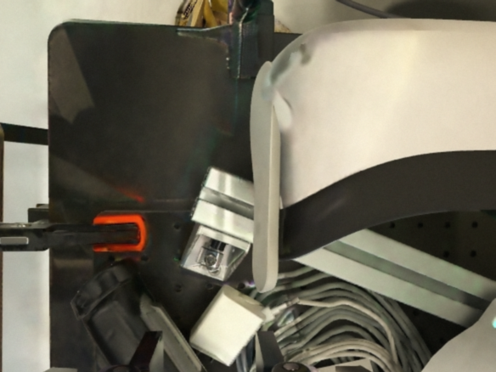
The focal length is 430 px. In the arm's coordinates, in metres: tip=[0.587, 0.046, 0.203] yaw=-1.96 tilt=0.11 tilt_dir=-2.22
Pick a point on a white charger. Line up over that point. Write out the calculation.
White charger: pixel (237, 310)
Spot straight below the gripper: (197, 270)
Offset right in the image ≈ 0.028 m
Offset up in the image ≈ -0.023 m
Image right, in the arm's axes = (cos(yaw), sin(yaw)) = (cos(-1.96), sin(-1.96)) = (-0.379, -0.925)
Image up, in the arm's axes = (-sin(yaw), cos(yaw)) = (0.925, -0.379)
Move = offset right × image right + offset up × image up = 0.028 × (-0.379, -0.925) + (-0.023) × (0.925, -0.379) = (-0.032, -0.017) m
Goal = tip + move = (0.587, 0.046) + (-0.032, -0.017) = (0.555, 0.029) m
Distance to move = √((-0.032)² + (-0.017)²) = 0.036 m
Lined up before the move (within 0.02 m)? 0.036 ≥ 0.02, so no
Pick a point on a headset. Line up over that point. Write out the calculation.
Headset: pixel (383, 94)
Spot straight below the gripper: (197, 270)
Offset right in the image ≈ 0.073 m
Offset up in the image ≈ 0.109 m
Image right, in the arm's axes = (cos(yaw), sin(yaw)) = (cos(-1.96), sin(-1.96)) = (-0.379, -0.925)
Image up, in the arm's axes = (-sin(yaw), cos(yaw)) = (0.925, -0.379)
Move = offset right × image right + offset up × image up = 0.073 × (-0.379, -0.925) + 0.109 × (0.925, -0.379) = (0.073, -0.109) m
Goal = tip + move = (0.587, 0.046) + (0.073, -0.109) = (0.660, -0.063) m
Distance to move = √(0.073² + (-0.109)²) = 0.131 m
Lined up before the move (within 0.02 m)? 0.131 ≥ 0.02, so no
